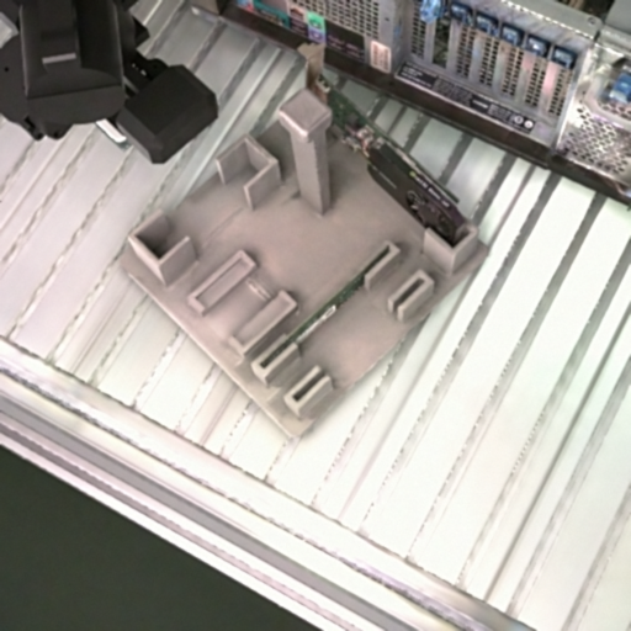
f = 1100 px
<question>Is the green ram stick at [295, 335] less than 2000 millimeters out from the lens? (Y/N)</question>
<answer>Y</answer>
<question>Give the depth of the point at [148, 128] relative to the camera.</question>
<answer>730 millimeters, roughly.</answer>
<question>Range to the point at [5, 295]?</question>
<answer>About 889 millimeters.</answer>
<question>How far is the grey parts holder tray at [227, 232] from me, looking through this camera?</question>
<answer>Close to 890 millimeters.</answer>
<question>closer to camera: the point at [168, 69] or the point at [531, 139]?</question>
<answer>Looks like the point at [168, 69].</answer>
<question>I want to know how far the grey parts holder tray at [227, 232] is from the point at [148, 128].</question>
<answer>Estimated: 174 millimeters.</answer>
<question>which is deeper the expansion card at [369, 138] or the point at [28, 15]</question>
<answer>The expansion card at [369, 138] is further away.</answer>
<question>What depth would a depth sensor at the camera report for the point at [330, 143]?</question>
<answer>Maybe 915 millimeters.</answer>
